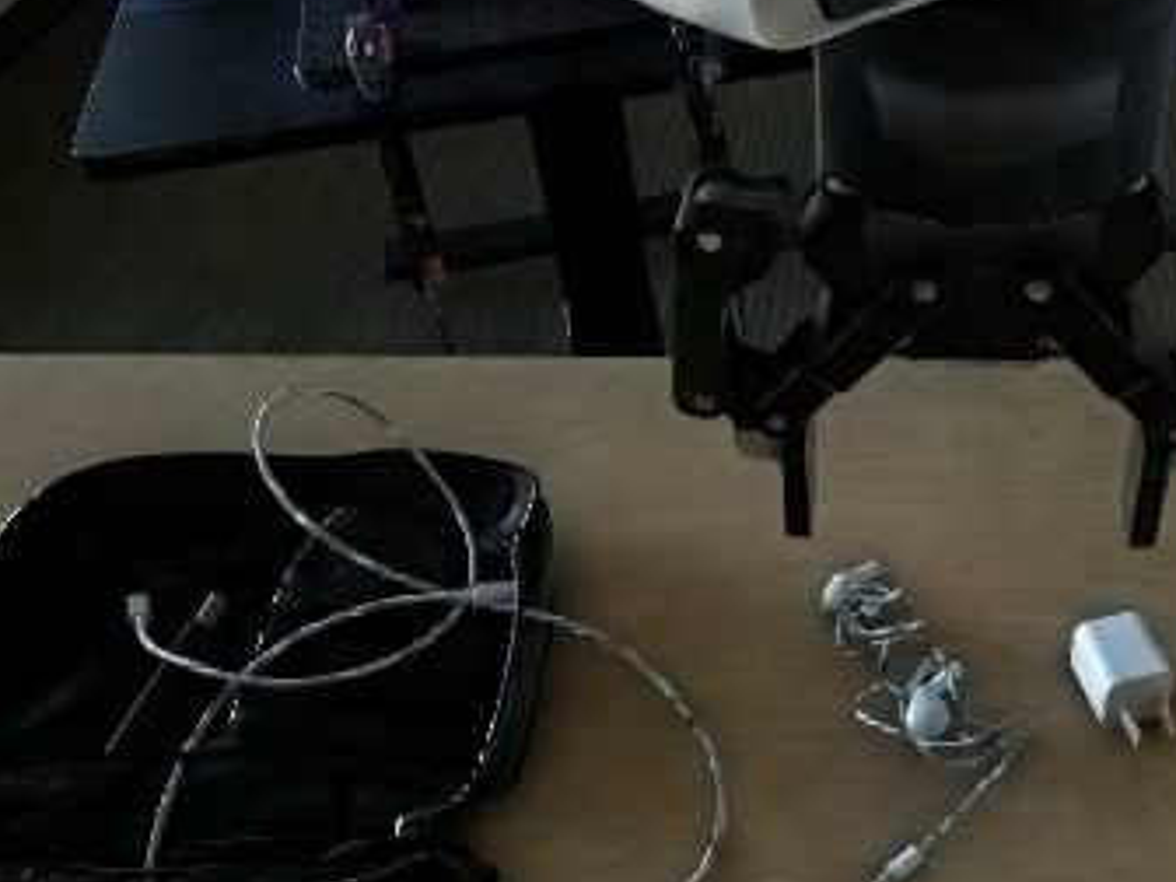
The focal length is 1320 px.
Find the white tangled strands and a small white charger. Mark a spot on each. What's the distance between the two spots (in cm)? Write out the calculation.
White tangled strands: at (925, 708), depth: about 43.9 cm
Small white charger: at (1118, 649), depth: about 45.1 cm
Gap across the image: about 7.0 cm
Depth gap = 45.1 - 43.9 = 1.2 cm
Distance = sqrt(gap across the image^2 + depth gap^2) = sqrt(7.0^2 + 1.2^2) = 7.1 cm
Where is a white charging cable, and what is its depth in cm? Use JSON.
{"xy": [141, 610], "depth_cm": 50.5}
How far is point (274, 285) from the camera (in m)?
2.01
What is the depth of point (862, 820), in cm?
43.8
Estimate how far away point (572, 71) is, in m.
0.83
